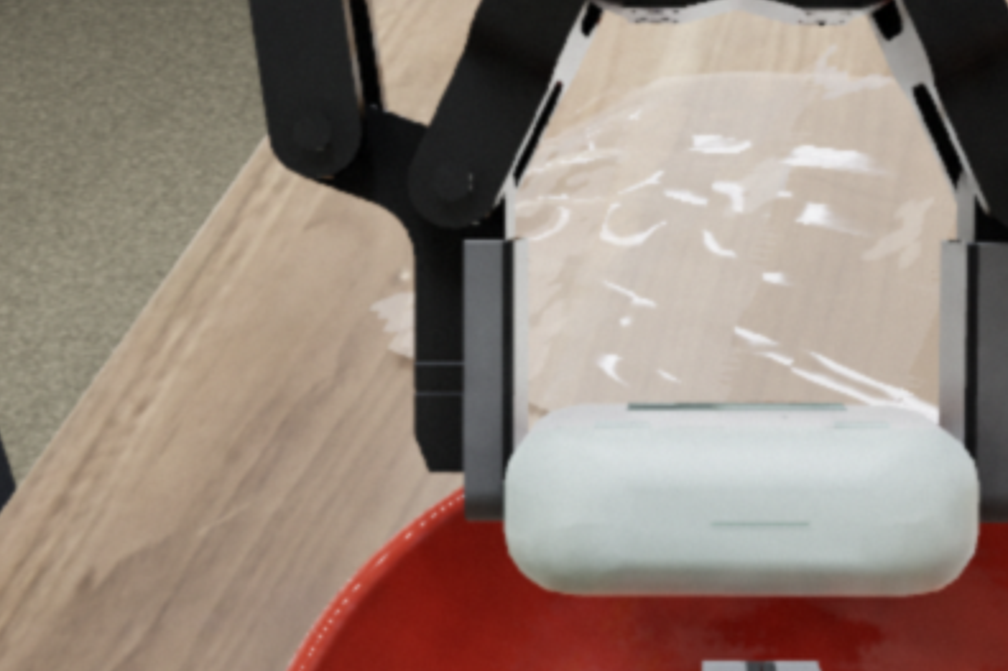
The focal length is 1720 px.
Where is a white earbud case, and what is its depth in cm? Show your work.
Pixel: (777, 503)
Edges: (505, 500), (976, 500)
Apparent size = 976 - 505 = 471 px
Actual size ≈ 5.7 cm
Depth = focal length · actual size / apparent size = 1720 · 5.7 / 471 = 20.8 cm
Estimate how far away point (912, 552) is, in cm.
20.5
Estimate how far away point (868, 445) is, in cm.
20.7
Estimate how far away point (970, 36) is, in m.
0.217
